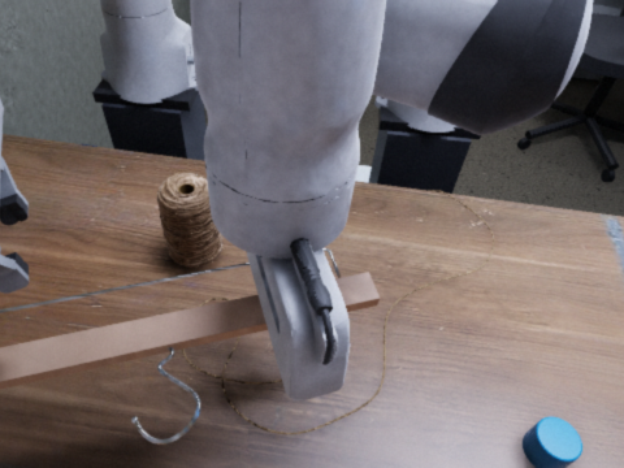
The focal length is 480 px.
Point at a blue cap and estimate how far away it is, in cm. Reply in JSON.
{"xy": [545, 437], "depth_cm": 44.0}
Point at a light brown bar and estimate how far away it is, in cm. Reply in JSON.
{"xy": [47, 354], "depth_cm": 35.5}
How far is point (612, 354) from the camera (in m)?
0.54
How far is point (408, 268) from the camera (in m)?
0.61
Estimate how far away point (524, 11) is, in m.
0.22
